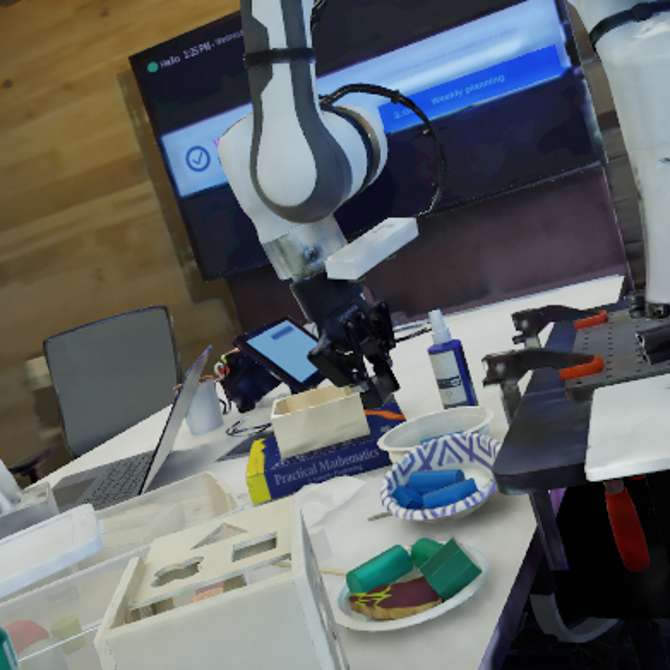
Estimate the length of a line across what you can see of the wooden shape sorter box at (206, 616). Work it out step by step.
True size ≈ 15.6 cm
Edges: (95, 651), (323, 581)
Size in the image = sqrt((323 - 95)^2 + (651 - 581)^2) = 239 px
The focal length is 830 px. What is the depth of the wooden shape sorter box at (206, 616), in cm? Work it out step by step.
Distance = focal length * true size / size in the image = 830 * 15.6 / 239 = 54.2 cm
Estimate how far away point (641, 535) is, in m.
0.737
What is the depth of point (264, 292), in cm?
259.4
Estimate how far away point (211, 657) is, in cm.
52.1
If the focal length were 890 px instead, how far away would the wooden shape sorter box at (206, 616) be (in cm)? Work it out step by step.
Distance = focal length * true size / size in the image = 890 * 15.6 / 239 = 58.1 cm
